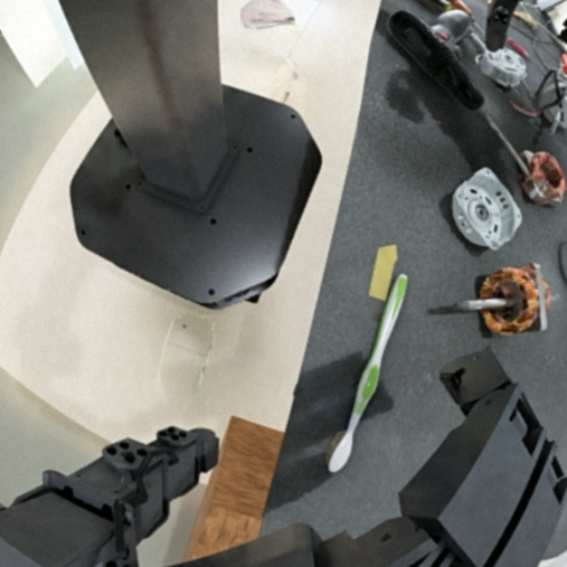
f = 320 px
Of the motor component at <561, 104> and pixel <220, 225>, the shallower in depth is the motor component at <561, 104>.
Of the motor housing at <476, 206> and pixel <481, 370>, the shallower in depth is pixel <481, 370>.
Of pixel <214, 62> and pixel <481, 554>, the shallower in depth is pixel <481, 554>.
Of pixel <219, 121> and pixel <491, 357>, the shallower in depth is pixel <491, 357>.
The picture puts pixel <226, 182> at a depth of 65 centimeters.
Measured point to point, the motor component at <561, 104> and pixel <491, 357> are 51 centimeters apart.
